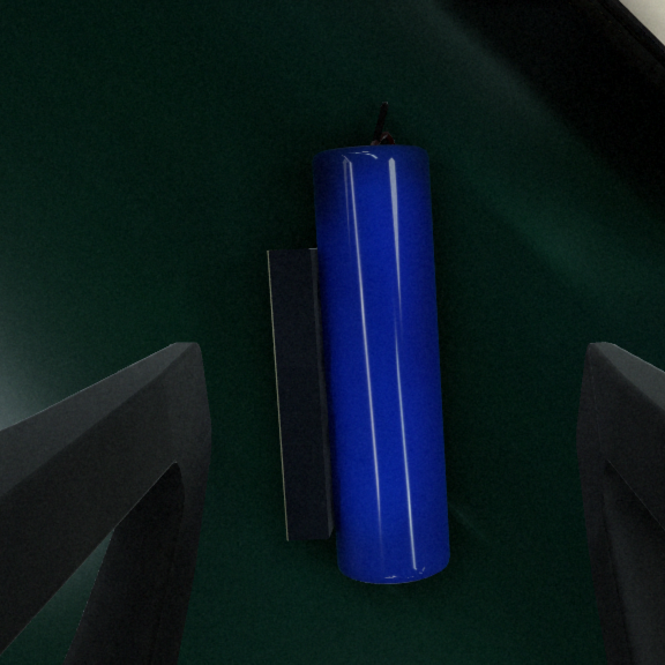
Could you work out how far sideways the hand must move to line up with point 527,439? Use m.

0.02 meters right

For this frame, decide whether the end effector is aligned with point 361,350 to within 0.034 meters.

yep

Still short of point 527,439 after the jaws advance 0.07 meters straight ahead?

nope

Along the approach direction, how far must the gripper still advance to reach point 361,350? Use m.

0.03 meters

